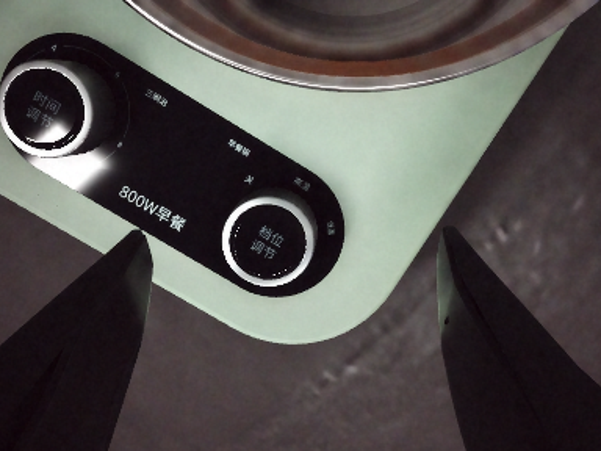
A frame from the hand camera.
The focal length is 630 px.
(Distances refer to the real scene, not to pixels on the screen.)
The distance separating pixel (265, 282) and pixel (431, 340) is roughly 0.114 m.
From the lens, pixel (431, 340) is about 0.301 m away.
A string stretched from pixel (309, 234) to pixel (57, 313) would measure 0.126 m.
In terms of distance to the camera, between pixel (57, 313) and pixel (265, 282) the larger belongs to pixel (265, 282).
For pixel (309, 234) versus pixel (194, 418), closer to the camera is pixel (309, 234).
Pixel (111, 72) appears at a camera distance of 0.229 m.
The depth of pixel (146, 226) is 0.239 m.
